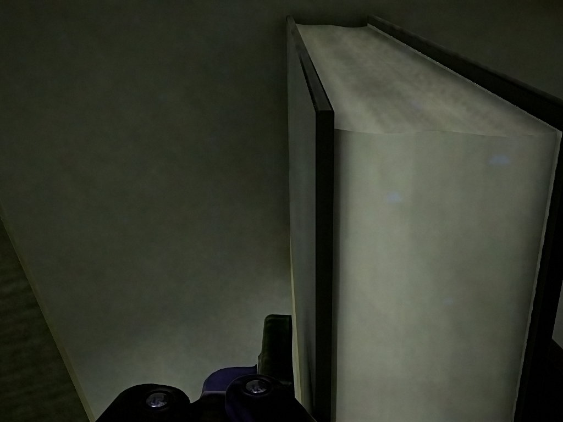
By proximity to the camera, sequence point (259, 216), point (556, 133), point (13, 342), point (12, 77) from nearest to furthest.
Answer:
point (556, 133)
point (12, 77)
point (259, 216)
point (13, 342)

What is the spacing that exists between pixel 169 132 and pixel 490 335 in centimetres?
25.4

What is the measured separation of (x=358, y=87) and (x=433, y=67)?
0.04m

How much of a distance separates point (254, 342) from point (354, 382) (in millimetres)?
282

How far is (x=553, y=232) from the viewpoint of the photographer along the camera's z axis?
4.34 inches

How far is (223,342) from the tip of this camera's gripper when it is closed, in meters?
0.25

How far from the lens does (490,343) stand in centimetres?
12.4

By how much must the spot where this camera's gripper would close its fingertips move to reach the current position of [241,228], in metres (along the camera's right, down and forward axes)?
(-0.057, -0.027, 0.203)

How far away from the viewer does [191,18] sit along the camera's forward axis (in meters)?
0.32

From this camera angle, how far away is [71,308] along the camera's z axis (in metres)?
0.38

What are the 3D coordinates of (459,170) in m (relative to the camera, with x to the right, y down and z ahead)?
(0.033, -0.007, 0.109)

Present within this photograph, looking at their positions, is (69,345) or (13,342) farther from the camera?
(13,342)

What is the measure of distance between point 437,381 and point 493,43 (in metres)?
0.27

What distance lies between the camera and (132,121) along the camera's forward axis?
33.6 cm

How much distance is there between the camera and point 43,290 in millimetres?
368

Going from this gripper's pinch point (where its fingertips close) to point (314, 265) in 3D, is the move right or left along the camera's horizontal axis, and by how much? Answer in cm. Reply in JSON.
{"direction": "left", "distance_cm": 2.6}

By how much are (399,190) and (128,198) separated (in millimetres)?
268

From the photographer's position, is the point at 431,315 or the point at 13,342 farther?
the point at 13,342

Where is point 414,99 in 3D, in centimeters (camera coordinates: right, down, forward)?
(3.0, -2.5, 13.3)

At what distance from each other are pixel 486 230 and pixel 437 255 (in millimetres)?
10

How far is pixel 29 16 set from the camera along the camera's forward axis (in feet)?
1.01

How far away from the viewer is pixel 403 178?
0.360 feet

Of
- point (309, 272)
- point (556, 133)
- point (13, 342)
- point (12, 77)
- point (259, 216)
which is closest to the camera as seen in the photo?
point (556, 133)

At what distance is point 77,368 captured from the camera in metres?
0.39

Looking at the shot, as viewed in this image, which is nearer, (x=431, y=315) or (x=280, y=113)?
(x=431, y=315)

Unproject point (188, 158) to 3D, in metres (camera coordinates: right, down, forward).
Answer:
(-0.055, -0.031, 0.348)

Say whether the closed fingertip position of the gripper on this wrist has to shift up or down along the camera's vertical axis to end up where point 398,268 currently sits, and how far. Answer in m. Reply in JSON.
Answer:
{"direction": "up", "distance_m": 0.026}
